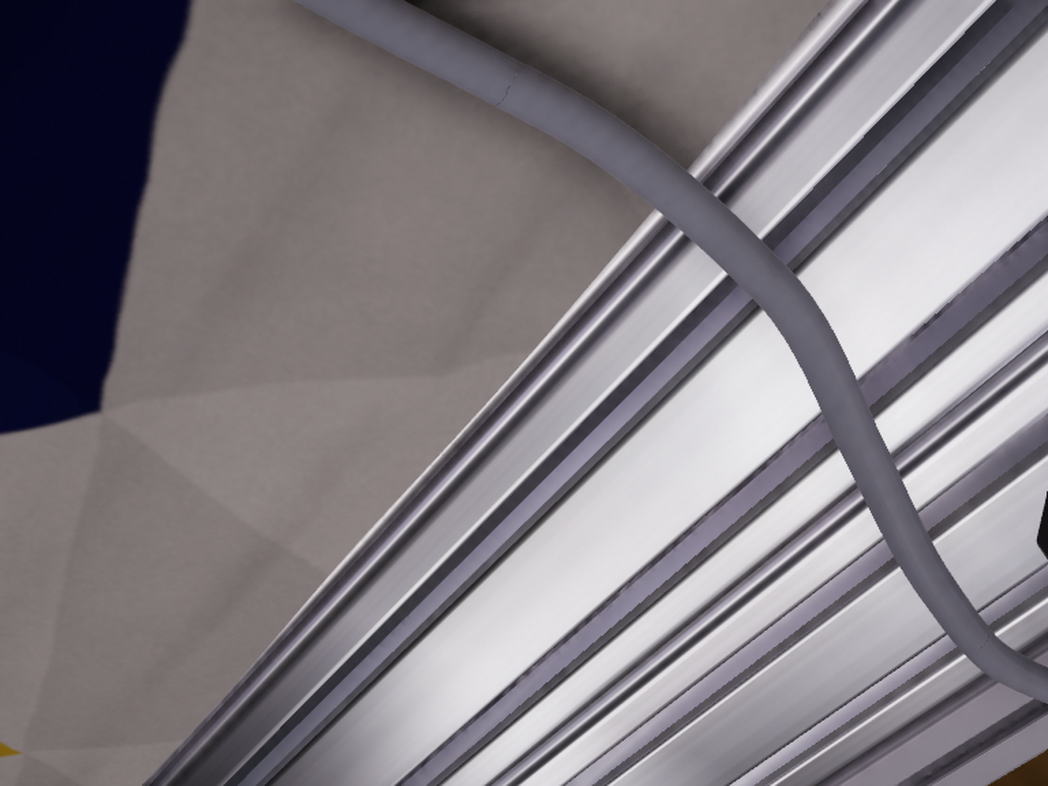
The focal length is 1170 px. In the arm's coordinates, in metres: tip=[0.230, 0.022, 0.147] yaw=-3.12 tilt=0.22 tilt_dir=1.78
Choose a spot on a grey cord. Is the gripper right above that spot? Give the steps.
Grey cord: at (733, 239)
Where the gripper would land: above the image
Gap right in the image ≈ 0.047 m
Gap up in the image ≈ -0.055 m
Image right, in the arm's axes = (cos(yaw), sin(yaw)) = (cos(-3.12), sin(-3.12)) = (-1.000, -0.022)
Image up, in the arm's axes = (-sin(yaw), cos(yaw)) = (0.022, -1.000)
Move = gap right × image right + gap up × image up = 0.047 × (-1.000, -0.022) + (-0.055) × (0.022, -1.000) = (-0.048, 0.054) m
New position = tip + move = (0.230, 0.022) + (-0.048, 0.054) = (0.182, 0.076) m
Distance to move = √((-0.048)² + 0.054²) = 0.072 m
Lined up (within 0.02 m)? 0.072 ≥ 0.02, so no
